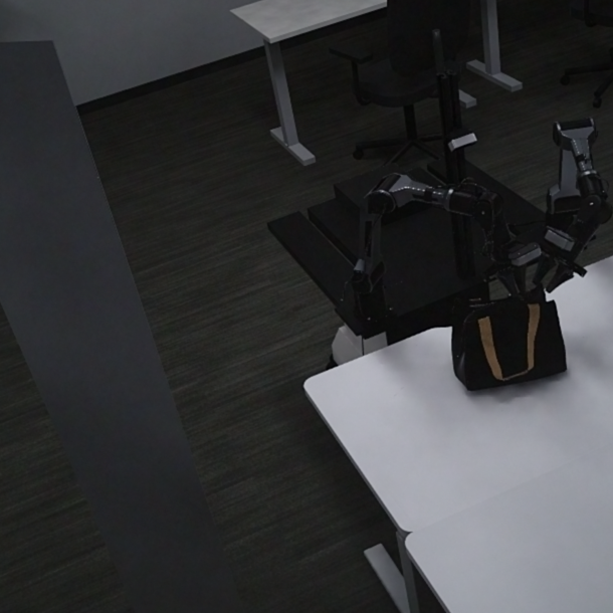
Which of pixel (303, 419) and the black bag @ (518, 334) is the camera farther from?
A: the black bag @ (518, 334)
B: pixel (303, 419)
B
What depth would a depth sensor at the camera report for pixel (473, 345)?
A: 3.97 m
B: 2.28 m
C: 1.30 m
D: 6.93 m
B
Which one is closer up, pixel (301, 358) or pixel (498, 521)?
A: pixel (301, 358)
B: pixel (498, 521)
B
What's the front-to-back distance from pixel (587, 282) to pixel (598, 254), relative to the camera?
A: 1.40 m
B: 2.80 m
A
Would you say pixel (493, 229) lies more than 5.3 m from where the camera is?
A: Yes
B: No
B
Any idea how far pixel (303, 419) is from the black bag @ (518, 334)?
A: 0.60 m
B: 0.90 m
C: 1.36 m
C
